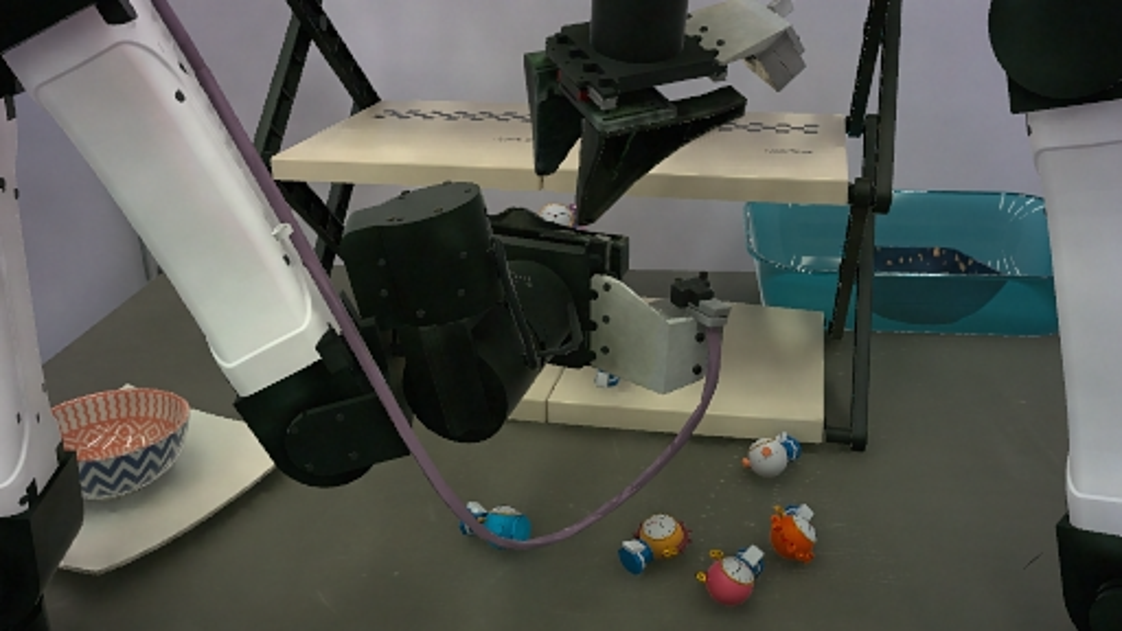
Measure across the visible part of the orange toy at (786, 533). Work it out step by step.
True size ~ 2.9 cm
Edges: (771, 533), (814, 533)
Size in the image = 814 - 771 = 43 px
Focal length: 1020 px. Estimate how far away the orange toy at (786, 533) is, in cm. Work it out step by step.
Distance = focal length * true size / size in the image = 1020 * 2.9 / 43 = 68.8 cm
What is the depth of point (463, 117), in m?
0.961
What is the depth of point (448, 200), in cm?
47.8
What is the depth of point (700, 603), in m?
0.656
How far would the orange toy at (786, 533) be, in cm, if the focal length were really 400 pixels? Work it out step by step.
Distance = focal length * true size / size in the image = 400 * 2.9 / 43 = 27.0 cm
